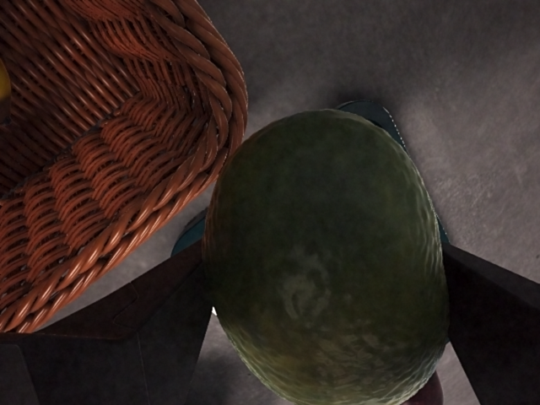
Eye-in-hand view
distance between the green avocado located at <329, 246> and the spot at pixel <24, 186> (centimeters) = 17.0
the green avocado located at <329, 246> or the spot at pixel <145, 145> farther away = spot at pixel <145, 145>
shallower of the spot at pixel <468, 35> and the spot at pixel <438, 164> = spot at pixel <468, 35>
camera-nearest of the spot at pixel <24, 186> and the spot at pixel <161, 326> = spot at pixel <161, 326>
the spot at pixel <286, 179> depth value (centimeters) = 6.8
Euclidean distance the spot at pixel <185, 299> to the spot at pixel <161, 326> (centimeters) = 1.2
the spot at pixel <185, 299> camera range (centimeters) = 8.0
